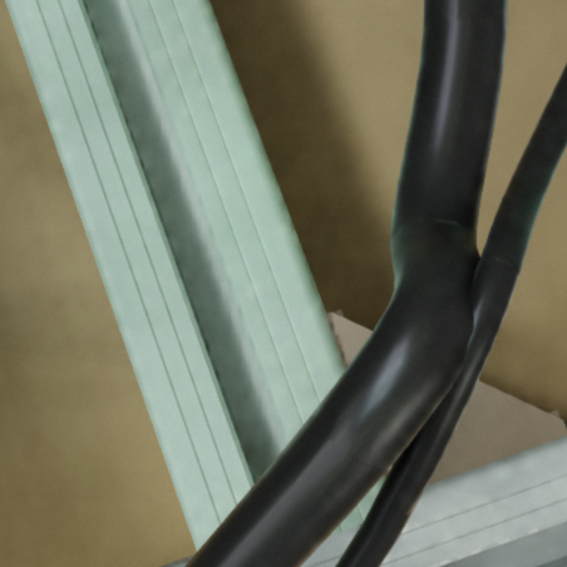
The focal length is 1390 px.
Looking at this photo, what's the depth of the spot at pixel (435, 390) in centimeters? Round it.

About 18 centimeters.

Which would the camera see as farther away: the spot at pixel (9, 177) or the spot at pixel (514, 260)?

The spot at pixel (9, 177) is deeper.

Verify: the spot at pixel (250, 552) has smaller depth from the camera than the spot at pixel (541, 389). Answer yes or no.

Yes.

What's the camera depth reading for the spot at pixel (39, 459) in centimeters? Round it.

About 31 centimeters.

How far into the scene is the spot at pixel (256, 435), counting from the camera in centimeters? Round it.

Roughly 28 centimeters from the viewpoint.

